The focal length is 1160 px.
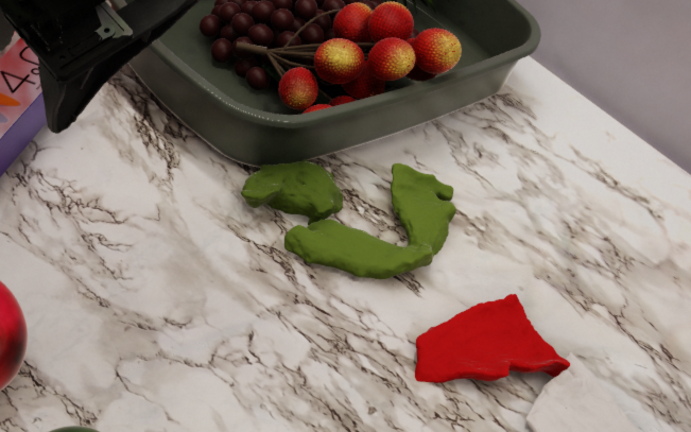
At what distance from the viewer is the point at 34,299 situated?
2.431 ft

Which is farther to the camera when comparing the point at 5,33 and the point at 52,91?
the point at 5,33

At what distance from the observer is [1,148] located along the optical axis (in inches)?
31.38

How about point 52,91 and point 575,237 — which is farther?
point 575,237

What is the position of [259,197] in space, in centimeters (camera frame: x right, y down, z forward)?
(-6.2, -1.3, 83.3)

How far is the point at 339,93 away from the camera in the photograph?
0.994 meters

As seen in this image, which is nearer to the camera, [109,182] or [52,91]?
[52,91]

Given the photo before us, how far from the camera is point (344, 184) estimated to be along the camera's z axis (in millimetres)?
910

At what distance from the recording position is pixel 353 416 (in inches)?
29.04

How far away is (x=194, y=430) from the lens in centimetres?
69.7

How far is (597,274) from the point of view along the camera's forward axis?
903mm

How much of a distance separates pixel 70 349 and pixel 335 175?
0.925 ft

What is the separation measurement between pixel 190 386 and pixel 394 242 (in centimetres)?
21.9

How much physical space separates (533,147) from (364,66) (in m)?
0.171

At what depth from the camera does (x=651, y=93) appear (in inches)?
41.53

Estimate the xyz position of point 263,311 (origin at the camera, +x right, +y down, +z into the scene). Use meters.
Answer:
(-0.055, 0.064, 0.786)

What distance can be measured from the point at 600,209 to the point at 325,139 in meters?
0.236
